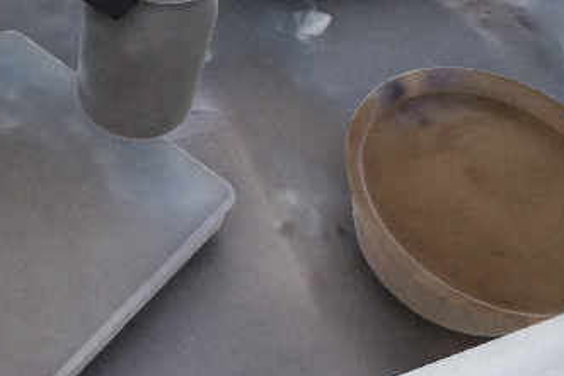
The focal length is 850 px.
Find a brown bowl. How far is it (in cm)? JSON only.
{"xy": [450, 307], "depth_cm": 37.9}
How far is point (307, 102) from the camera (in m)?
0.498
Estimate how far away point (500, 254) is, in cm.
39.9
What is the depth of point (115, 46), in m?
0.316
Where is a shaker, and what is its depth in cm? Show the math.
Pixel: (154, 80)
Endpoints: (78, 51), (204, 62)
Size in the image = √((204 − 78)² + (62 − 51)²) = 126 px
True size ≈ 5.0 cm
Distance = focal length × true size ÷ size in the image = 850 × 5.0 ÷ 126 = 33.7 cm
